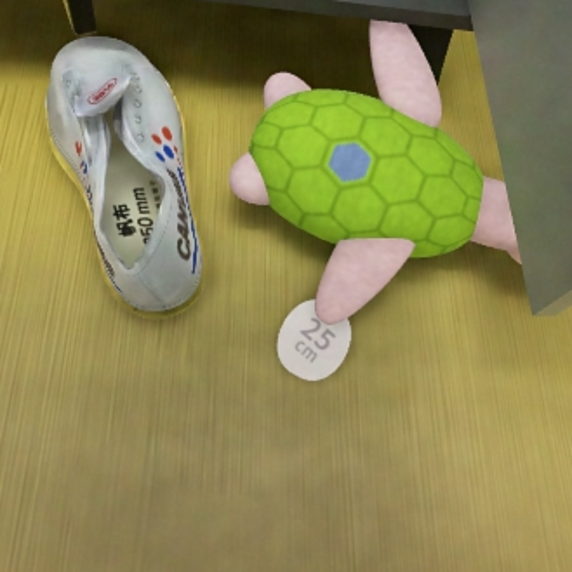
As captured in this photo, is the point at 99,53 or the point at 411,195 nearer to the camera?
the point at 411,195

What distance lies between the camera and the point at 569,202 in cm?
34.2

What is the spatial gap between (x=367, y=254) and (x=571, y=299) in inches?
5.55

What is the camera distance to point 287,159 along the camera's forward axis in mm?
443

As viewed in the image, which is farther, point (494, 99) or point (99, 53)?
point (99, 53)

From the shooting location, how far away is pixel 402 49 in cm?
46.9

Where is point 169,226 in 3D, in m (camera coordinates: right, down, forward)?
(-0.078, -0.040, 0.439)

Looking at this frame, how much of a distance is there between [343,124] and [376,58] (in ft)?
0.228

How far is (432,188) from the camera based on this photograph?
440 mm

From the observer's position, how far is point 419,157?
44.0cm

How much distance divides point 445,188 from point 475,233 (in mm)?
48

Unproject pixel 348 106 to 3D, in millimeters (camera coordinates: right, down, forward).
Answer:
(43, -125, 448)

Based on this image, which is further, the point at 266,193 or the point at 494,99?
the point at 266,193

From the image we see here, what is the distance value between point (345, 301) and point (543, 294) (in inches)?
5.51

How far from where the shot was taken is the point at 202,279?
475mm

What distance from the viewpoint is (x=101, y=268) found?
468mm

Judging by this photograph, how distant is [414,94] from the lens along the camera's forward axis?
1.511 feet
